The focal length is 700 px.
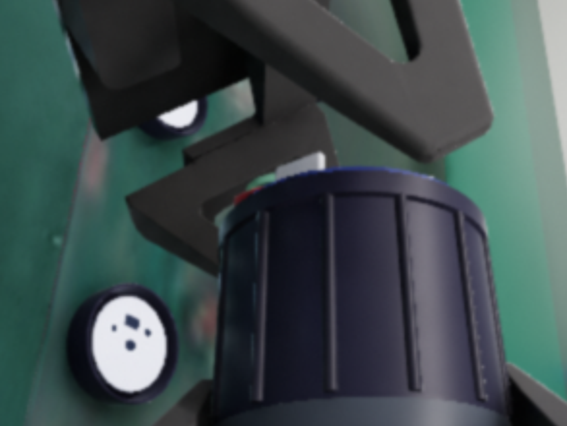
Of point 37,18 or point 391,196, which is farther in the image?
point 37,18

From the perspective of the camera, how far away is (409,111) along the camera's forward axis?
0.106m

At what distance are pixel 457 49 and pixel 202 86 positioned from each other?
0.416 ft

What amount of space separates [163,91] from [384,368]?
0.134 meters

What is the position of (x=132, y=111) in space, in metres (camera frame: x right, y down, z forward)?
(-0.046, -0.031, 0.217)

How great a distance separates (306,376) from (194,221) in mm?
99

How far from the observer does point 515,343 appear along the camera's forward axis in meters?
0.968

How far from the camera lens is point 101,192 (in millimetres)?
430

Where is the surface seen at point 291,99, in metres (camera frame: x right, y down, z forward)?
(0.003, -0.035, 0.218)

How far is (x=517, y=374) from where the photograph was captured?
0.417ft

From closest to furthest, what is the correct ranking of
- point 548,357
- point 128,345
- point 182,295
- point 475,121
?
point 475,121, point 128,345, point 182,295, point 548,357

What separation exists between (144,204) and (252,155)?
0.117 feet

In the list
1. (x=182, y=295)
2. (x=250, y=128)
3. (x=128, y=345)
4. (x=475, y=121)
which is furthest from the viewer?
(x=182, y=295)

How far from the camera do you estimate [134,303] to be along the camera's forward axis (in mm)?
407

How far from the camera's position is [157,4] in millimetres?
156

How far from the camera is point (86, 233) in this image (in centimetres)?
41.4

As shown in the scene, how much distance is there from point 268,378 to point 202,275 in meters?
0.373

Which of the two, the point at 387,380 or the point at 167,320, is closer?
the point at 387,380

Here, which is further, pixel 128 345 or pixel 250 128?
pixel 128 345

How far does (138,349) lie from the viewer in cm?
40.1

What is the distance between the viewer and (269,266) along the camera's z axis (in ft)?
0.410

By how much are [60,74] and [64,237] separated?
100 millimetres

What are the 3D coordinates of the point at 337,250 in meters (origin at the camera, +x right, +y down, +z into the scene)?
(0.009, 0.006, 0.120)
